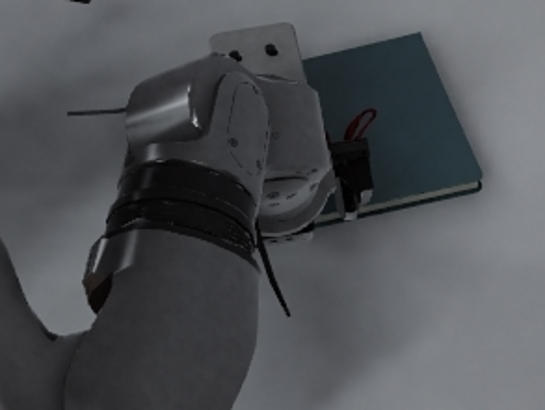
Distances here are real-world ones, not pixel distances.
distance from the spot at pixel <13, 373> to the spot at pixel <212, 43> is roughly 0.29 m
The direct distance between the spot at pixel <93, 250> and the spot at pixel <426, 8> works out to 0.48 m.
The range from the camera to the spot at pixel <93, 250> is 0.41 m.
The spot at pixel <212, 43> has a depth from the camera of 0.60 m.
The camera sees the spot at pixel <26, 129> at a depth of 0.78 m.
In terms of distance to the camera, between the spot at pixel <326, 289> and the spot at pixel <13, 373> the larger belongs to the spot at pixel <326, 289>.
